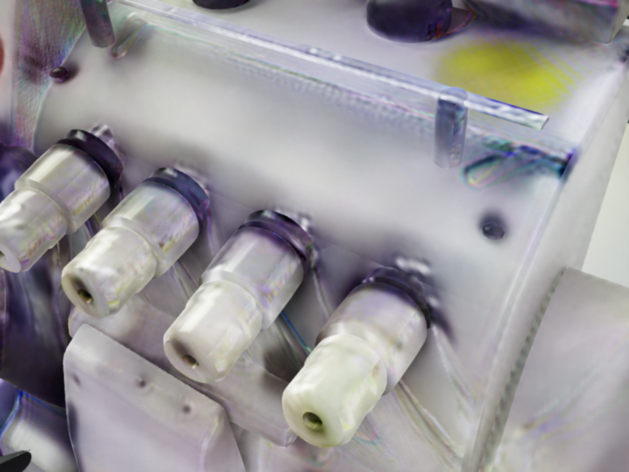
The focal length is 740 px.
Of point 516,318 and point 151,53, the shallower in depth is point 516,318.
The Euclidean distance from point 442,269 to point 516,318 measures 26 mm.
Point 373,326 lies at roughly 173 mm from the camera.
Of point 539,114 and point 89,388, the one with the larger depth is point 89,388.
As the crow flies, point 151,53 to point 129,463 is 141 mm.
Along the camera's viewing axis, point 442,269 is 188 mm out.
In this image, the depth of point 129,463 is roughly 263 mm.
